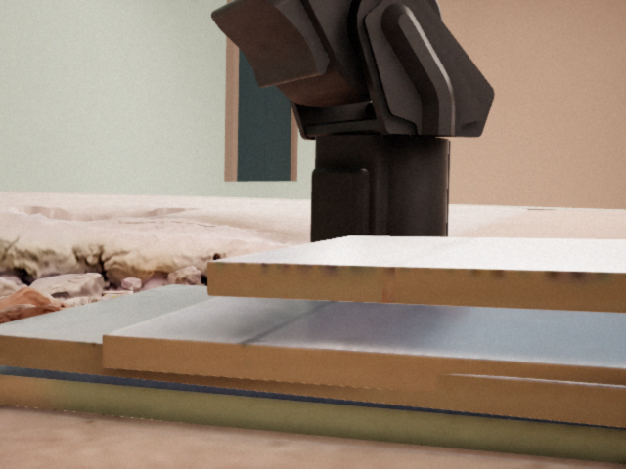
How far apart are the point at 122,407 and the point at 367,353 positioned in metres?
0.060

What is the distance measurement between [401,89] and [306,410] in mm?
196

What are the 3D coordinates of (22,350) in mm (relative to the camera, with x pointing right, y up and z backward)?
(-68, -27, -205)

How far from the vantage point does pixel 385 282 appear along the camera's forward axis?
0.174m

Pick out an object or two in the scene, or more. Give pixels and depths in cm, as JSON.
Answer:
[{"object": "pale tile", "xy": [534, 260], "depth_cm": 18.4}]

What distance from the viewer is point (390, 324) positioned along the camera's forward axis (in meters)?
0.206

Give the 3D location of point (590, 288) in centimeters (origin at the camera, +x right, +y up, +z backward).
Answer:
(5.0, -1.0, -16.0)

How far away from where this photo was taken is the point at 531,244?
232 millimetres

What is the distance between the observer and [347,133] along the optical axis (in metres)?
0.385

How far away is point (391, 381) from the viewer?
0.174m

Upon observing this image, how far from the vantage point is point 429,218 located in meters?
0.380

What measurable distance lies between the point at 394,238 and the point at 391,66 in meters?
0.110

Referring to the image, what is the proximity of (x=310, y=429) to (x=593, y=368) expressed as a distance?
58 mm

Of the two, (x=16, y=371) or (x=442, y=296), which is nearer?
(x=442, y=296)

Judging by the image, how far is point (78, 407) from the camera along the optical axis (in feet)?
0.664

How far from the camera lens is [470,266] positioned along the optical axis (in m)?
0.171

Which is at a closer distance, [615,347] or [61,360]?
[615,347]

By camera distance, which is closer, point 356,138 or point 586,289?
point 586,289
